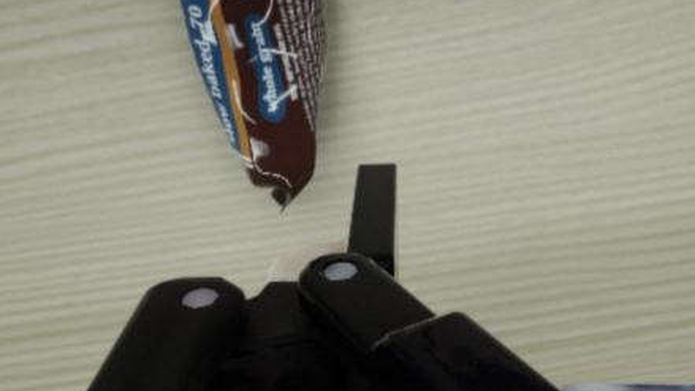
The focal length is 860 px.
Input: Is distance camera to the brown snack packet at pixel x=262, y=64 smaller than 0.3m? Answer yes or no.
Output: Yes
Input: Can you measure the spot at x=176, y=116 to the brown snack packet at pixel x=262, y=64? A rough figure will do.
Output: 0.04m
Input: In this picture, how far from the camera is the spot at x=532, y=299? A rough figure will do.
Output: 0.30m
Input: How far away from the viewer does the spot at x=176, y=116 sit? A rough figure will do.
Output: 0.28m
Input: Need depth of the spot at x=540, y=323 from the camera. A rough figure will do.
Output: 0.30m
